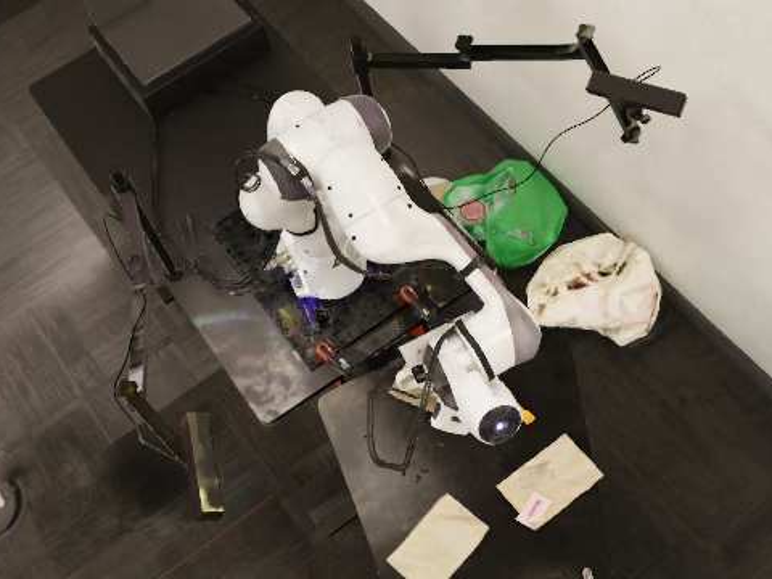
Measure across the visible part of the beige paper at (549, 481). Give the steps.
True span ≈ 16.2 cm
Edges: (516, 508), (585, 454)
Apparent span = √((585 − 516)² + (508 − 454)²) = 88 px
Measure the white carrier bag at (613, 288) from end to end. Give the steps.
True span ≈ 36.6 cm
Edges: (537, 270), (659, 300)
Apparent span = √((659 − 537)² + (300 − 270)²) = 126 px
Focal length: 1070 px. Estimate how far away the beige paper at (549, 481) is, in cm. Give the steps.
Depth = focal length × true span / apparent span = 1070 × 16.2 / 88 = 197.0 cm
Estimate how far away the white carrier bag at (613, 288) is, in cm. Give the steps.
Depth = focal length × true span / apparent span = 1070 × 36.6 / 126 = 310.8 cm
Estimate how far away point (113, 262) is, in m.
3.558
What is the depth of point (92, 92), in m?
2.703
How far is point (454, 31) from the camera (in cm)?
330.5
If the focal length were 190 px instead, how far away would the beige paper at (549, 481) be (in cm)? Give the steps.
Depth = focal length × true span / apparent span = 190 × 16.2 / 88 = 35.0 cm
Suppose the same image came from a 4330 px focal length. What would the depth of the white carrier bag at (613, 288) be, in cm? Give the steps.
Depth = focal length × true span / apparent span = 4330 × 36.6 / 126 = 1257.8 cm
